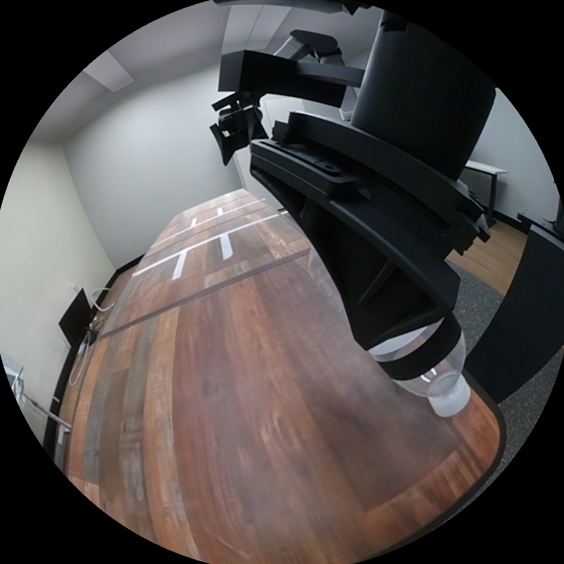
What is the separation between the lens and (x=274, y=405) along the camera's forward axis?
17.8 cm

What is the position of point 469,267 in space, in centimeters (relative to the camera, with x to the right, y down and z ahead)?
(150.6, -11.7, 110.8)

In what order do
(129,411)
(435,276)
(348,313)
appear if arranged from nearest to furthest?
(435,276) < (348,313) < (129,411)

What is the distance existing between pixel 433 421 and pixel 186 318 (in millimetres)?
380

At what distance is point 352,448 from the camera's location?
0.411 feet

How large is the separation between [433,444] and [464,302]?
51.67 inches

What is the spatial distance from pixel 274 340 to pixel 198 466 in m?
0.180

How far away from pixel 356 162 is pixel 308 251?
0.325 meters

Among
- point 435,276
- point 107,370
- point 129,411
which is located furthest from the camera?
point 107,370

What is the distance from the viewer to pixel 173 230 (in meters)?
0.950

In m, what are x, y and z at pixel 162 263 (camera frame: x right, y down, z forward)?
(-0.396, -0.061, 0.584)

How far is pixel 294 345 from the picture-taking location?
235 mm

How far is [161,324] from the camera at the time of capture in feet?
1.074

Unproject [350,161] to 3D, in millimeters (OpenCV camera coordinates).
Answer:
(33, -59, 82)

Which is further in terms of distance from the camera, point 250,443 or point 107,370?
point 107,370

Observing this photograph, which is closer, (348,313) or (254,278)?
(348,313)

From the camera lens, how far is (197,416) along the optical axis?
0.178 meters

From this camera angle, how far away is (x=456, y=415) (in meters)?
0.107

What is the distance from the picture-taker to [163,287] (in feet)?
1.460

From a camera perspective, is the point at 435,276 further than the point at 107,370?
No

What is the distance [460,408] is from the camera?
8.0 centimetres

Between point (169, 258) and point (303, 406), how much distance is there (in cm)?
62.6

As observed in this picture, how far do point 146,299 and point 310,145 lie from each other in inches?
19.65
